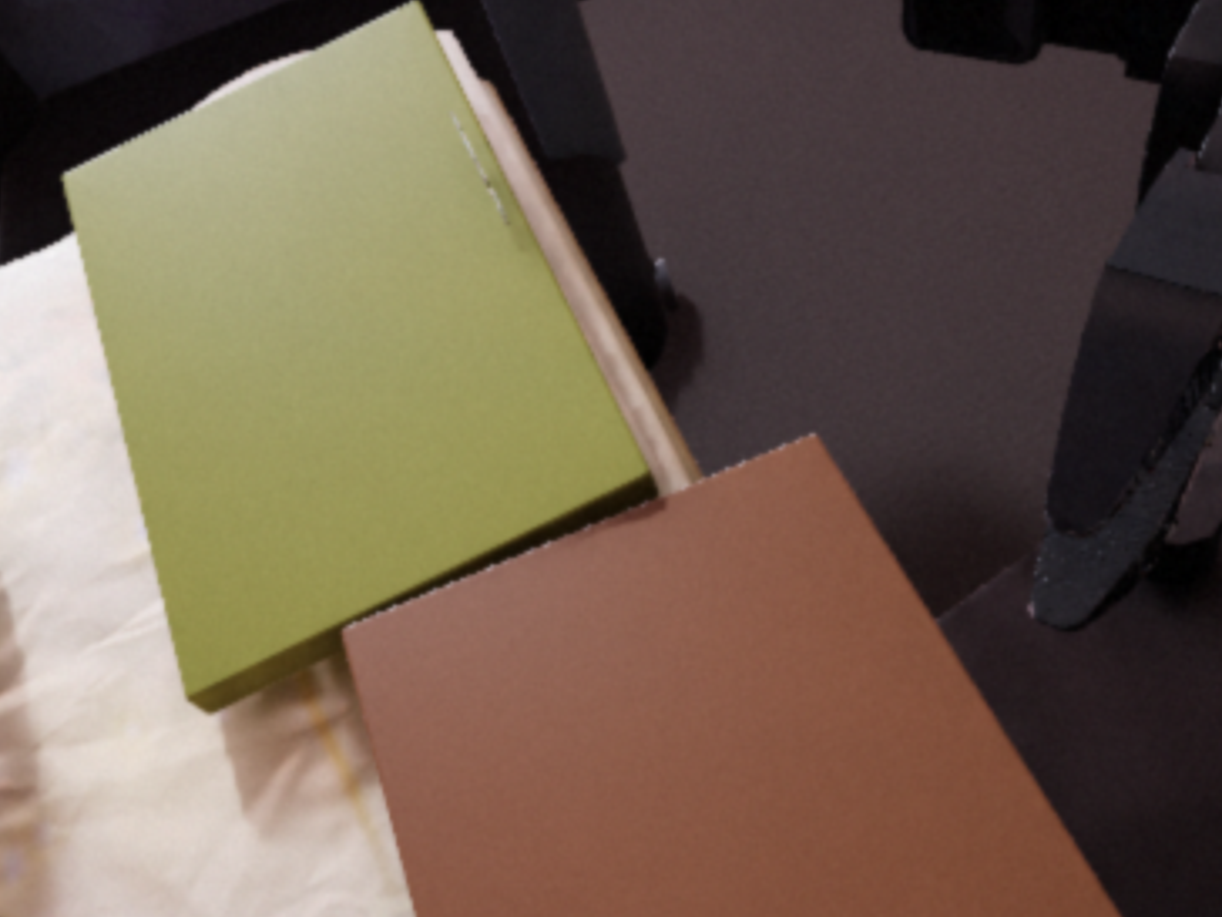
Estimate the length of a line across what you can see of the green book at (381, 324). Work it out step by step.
Real size ≈ 12.9 cm
Endpoints: (127, 449), (539, 247)
Size in the image = √((539 - 127)² + (449 - 247)²) = 459 px
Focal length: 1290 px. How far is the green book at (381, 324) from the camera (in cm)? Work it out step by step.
Distance from the camera = focal length · real size / size in the image = 1290 · 12.9 / 459 = 36.3 cm
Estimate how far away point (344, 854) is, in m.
0.31
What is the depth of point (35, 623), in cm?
36.6
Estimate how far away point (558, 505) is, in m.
0.32
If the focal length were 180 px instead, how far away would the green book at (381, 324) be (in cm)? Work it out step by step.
Distance from the camera = focal length · real size / size in the image = 180 · 12.9 / 459 = 5.1 cm
